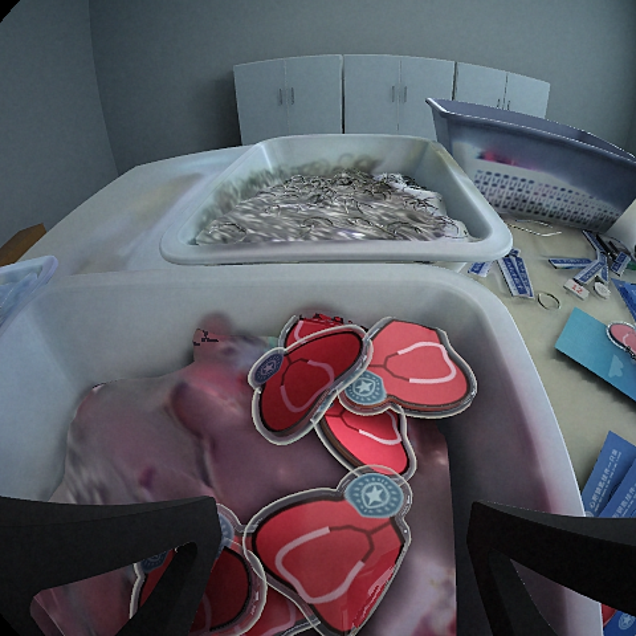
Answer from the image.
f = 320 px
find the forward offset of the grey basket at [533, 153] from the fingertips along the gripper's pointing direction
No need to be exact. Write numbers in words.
ten inches
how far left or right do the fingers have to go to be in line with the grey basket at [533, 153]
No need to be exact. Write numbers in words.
nine inches to the right
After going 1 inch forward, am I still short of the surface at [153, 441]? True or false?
true
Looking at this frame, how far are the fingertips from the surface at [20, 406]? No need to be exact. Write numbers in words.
nine inches
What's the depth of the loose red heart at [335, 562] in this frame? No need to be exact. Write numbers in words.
three inches
